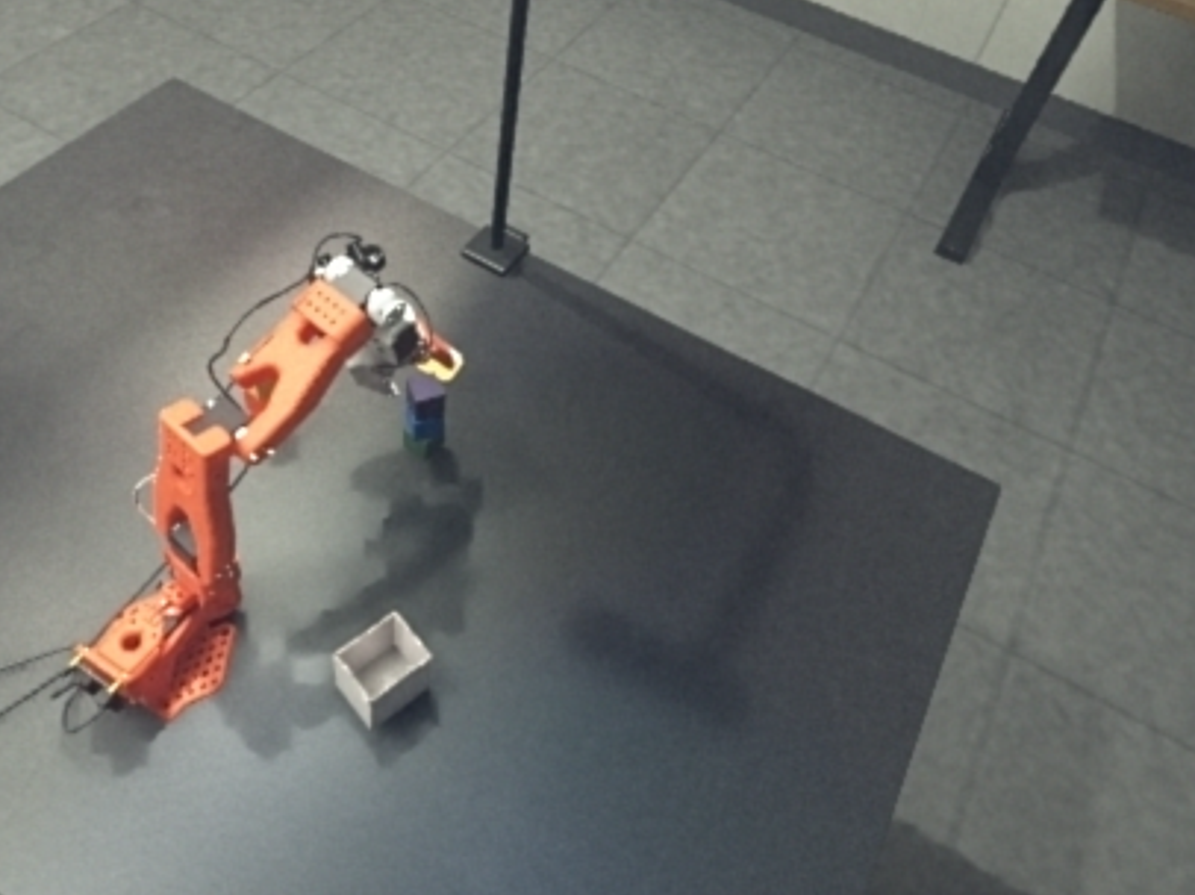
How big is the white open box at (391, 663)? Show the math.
Real size ≈ 7.1 cm
Opposite edges: (345, 697), (420, 642)
Size in the image = √((420 - 345)² + (697 - 642)²) = 93 px
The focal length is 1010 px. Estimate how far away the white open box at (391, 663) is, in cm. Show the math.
Depth = focal length × real size / size in the image = 1010 × 7.1 / 93 = 77.1 cm
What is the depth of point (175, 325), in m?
1.038
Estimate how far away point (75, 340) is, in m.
1.012
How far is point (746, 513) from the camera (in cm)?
96.3
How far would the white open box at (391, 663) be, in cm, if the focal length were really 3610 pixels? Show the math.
Depth = focal length × real size / size in the image = 3610 × 7.1 / 93 = 275.6 cm
